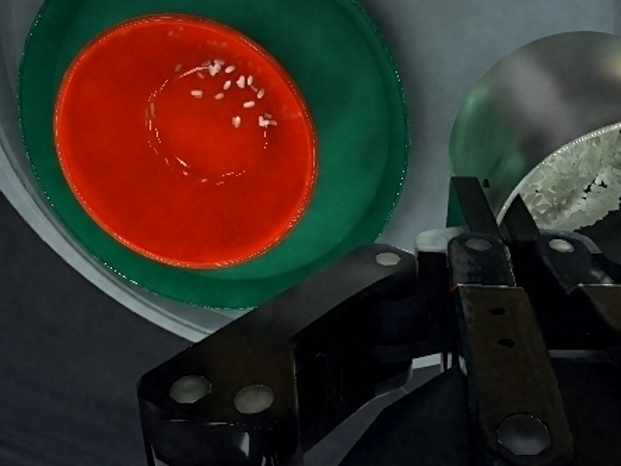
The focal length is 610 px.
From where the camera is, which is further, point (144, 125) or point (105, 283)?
point (105, 283)

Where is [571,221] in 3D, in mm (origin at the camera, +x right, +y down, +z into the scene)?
(93, -4, 213)

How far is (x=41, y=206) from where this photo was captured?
0.33 metres

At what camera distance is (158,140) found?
0.30 meters

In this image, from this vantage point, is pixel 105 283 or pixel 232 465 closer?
pixel 232 465

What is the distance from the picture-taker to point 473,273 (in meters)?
0.11

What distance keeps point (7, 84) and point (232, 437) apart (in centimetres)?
28.3

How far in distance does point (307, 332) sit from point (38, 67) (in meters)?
0.25

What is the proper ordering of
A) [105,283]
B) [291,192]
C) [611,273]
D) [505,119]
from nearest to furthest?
[611,273]
[505,119]
[291,192]
[105,283]

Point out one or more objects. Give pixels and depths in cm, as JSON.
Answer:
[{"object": "red bowl", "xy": [147, 154], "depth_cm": 30.0}]

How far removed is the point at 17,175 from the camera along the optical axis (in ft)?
1.04

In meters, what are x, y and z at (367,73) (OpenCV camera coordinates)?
(0.026, -0.074, 0.282)

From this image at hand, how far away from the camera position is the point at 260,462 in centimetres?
8.2

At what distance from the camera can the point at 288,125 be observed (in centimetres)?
27.9

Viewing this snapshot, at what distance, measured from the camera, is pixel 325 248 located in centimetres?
32.7

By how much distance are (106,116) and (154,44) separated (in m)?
0.04

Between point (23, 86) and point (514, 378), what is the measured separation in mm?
274

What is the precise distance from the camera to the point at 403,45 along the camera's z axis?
0.28m
